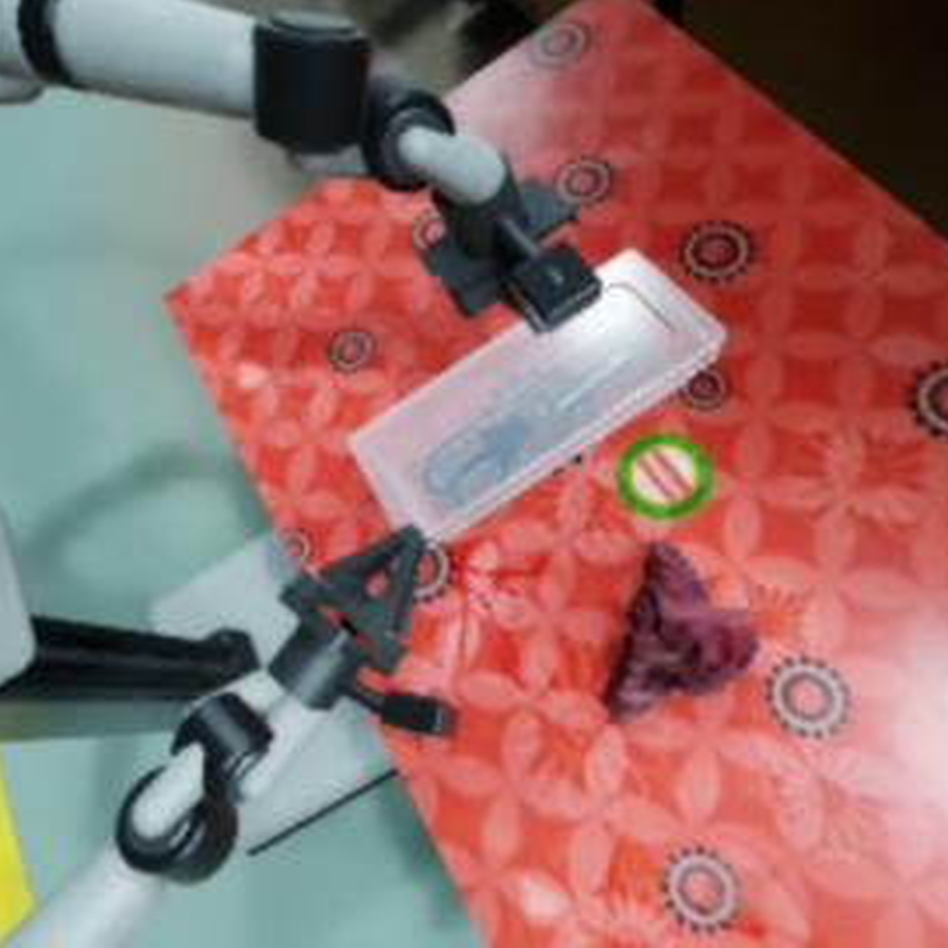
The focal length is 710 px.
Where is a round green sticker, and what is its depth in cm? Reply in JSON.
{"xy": [666, 467], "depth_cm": 59.3}
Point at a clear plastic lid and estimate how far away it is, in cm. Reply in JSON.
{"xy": [638, 306], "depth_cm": 56.5}
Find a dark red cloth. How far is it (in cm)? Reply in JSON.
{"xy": [673, 613], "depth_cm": 50.5}
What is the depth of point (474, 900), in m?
0.528
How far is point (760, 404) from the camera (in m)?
0.589
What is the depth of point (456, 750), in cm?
56.5
